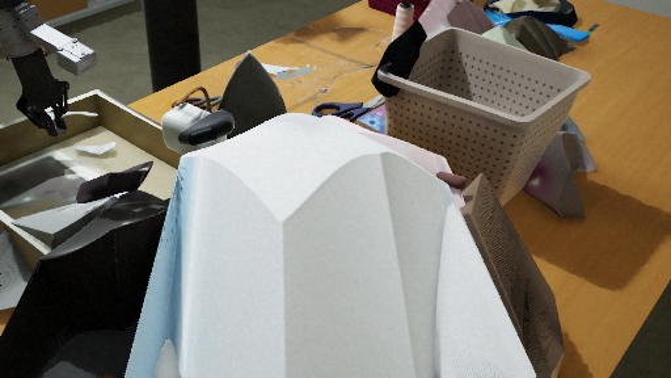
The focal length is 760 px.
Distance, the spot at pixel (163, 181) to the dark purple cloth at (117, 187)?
Roughly 24 centimeters.
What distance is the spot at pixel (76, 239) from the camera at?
Roughly 100 centimeters.
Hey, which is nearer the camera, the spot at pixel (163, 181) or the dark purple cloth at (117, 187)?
The dark purple cloth at (117, 187).
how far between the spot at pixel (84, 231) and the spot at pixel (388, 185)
Roughly 43 centimeters.
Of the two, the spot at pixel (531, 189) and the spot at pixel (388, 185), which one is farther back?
The spot at pixel (531, 189).
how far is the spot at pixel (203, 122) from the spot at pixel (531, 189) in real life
Roughly 58 centimeters.
